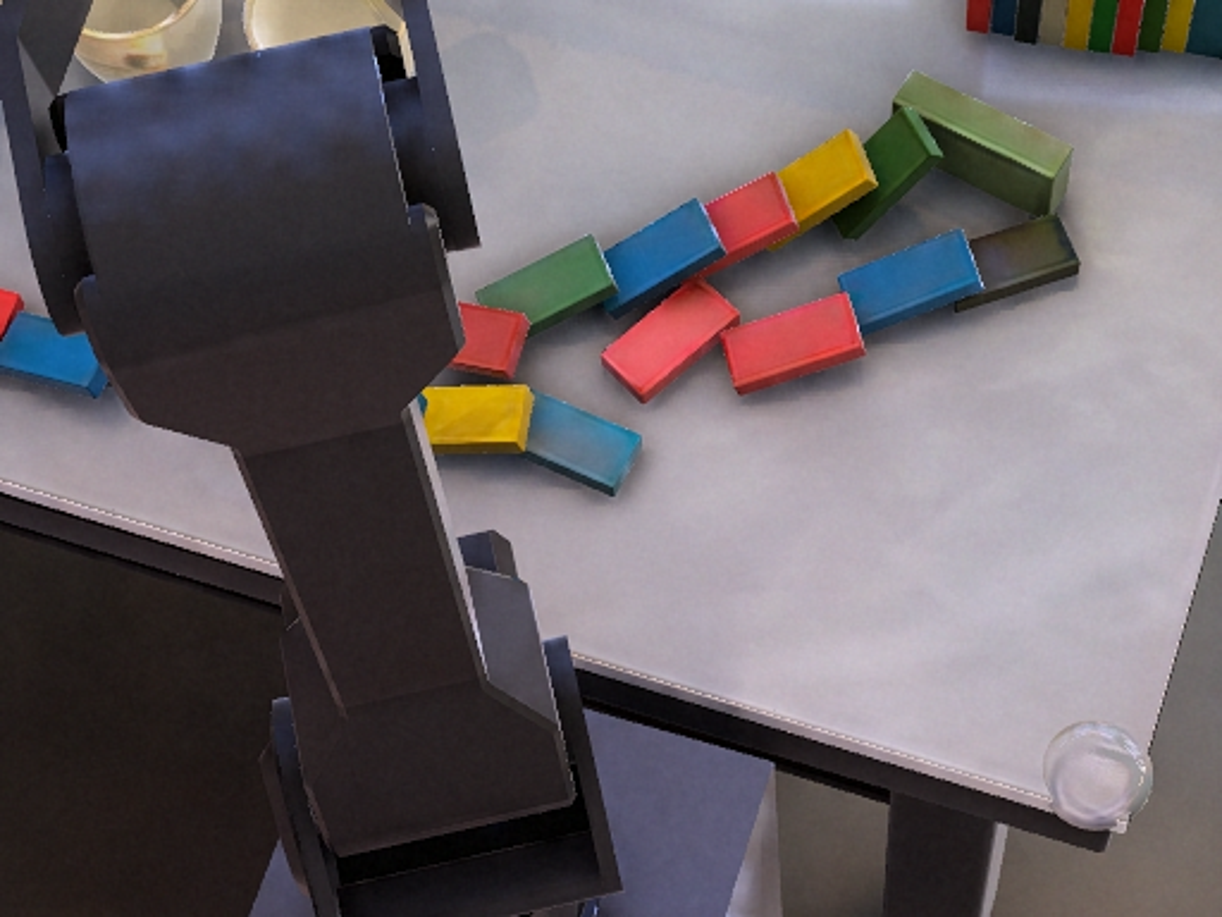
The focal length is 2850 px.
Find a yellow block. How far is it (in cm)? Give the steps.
Pixel: (473, 431)
Endpoints: (478, 386), (478, 453)
Span in the image = 453 - 386 = 67 px
Physical span ≈ 2.2 cm
Depth = focal length × physical span / span in the image = 2850 × 2.2 / 67 = 93.6 cm
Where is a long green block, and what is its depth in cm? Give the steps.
Pixel: (986, 158)
Endpoints: (892, 102), (1066, 187)
Span in the image = √((1066 - 892)² + (187 - 102)²) = 194 px
Physical span ≈ 6.4 cm
Depth = focal length × physical span / span in the image = 2850 × 6.4 / 194 = 94.0 cm
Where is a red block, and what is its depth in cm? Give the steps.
Pixel: (693, 335)
Endpoints: (619, 382), (721, 296)
Span in the image = √((721 - 619)² + (382 - 296)²) = 133 px
Physical span ≈ 4.5 cm
Depth = focal length × physical span / span in the image = 2850 × 4.5 / 133 = 96.4 cm
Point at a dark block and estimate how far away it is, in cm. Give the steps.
Pixel: (1017, 271)
Endpoints: (999, 231), (1019, 293)
Span in the image = √((1019 - 999)² + (293 - 231)²) = 65 px
Physical span ≈ 2.2 cm
Depth = focal length × physical span / span in the image = 2850 × 2.2 / 65 = 96.5 cm
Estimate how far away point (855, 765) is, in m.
0.906
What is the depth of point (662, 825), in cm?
87.8
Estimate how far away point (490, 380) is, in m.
0.946
